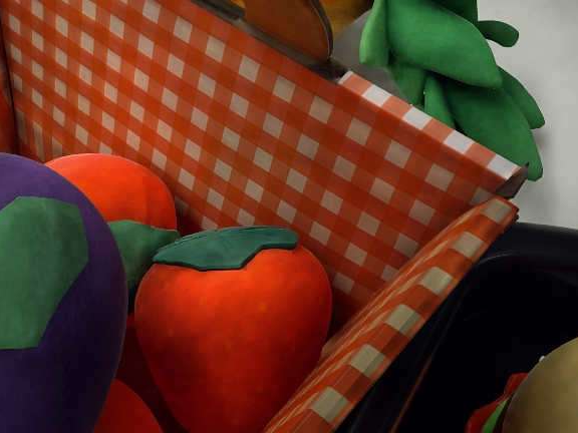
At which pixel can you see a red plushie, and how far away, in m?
(253, 330), 0.180 m

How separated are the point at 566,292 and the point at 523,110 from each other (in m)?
0.08

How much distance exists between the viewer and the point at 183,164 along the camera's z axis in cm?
22.2

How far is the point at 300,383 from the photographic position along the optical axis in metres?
0.19

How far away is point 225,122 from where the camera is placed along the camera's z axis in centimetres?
20.6

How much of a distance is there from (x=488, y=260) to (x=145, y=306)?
0.10m

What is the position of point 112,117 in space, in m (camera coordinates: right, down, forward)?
(-0.050, -0.028, 0.231)

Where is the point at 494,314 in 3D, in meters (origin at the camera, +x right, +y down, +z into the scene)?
(0.065, 0.031, 0.259)

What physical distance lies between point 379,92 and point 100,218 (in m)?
0.07

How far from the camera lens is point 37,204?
0.15 meters

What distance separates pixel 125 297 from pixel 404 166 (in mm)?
67

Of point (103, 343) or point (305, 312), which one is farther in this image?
point (305, 312)

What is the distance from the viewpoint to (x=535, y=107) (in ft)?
0.96

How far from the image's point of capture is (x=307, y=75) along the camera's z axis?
0.612 feet

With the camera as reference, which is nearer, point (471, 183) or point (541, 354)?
point (471, 183)

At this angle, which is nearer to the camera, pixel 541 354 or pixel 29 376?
pixel 29 376

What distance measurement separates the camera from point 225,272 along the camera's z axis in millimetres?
186

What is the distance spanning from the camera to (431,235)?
0.610 feet
